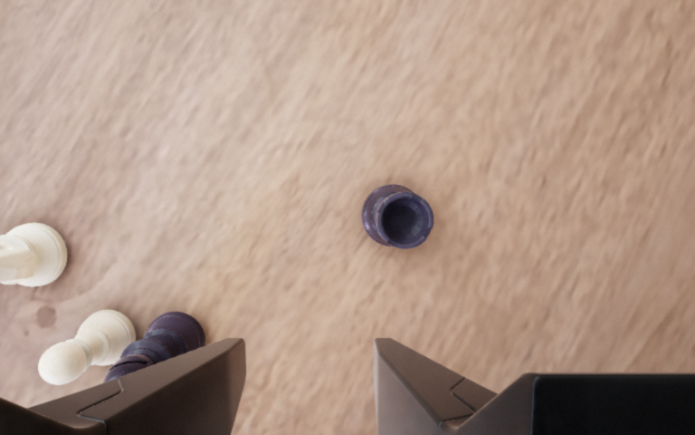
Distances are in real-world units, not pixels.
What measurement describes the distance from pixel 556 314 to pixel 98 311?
0.549 ft

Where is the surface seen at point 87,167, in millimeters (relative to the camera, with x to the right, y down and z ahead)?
(-94, -18, 156)

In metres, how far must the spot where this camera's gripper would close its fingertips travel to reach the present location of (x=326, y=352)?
0.06

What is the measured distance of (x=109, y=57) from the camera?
6.08 inches

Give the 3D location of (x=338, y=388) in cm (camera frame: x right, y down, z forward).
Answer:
(-0.3, 6.3, 16.0)

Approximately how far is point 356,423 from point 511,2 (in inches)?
6.39

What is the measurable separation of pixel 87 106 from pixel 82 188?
30mm

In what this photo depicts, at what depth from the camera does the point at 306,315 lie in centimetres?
15.9

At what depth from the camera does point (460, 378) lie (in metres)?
0.07

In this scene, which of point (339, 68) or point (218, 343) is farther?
point (339, 68)

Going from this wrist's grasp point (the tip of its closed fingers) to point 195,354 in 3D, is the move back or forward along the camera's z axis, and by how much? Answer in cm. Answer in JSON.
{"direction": "back", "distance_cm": 1.9}

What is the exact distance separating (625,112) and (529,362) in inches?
3.80

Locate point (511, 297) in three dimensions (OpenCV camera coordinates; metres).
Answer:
(0.060, 0.029, 0.159)

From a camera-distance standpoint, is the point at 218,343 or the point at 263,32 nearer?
the point at 218,343

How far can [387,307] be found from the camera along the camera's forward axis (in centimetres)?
15.9

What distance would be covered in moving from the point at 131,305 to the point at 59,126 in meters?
0.07

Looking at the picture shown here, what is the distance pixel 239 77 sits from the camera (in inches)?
6.10

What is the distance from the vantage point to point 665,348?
160mm

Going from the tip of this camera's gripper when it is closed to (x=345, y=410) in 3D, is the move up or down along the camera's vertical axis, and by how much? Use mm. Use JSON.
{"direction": "down", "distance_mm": 37}

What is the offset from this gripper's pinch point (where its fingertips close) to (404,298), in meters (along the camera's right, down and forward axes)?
(0.030, -0.005, 0.054)

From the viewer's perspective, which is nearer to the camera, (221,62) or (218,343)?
(218,343)

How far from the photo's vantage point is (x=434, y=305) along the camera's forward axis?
0.521 feet

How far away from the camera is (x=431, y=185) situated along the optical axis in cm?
15.7

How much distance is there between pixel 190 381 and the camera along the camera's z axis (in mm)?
73

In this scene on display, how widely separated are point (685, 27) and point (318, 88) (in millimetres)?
132
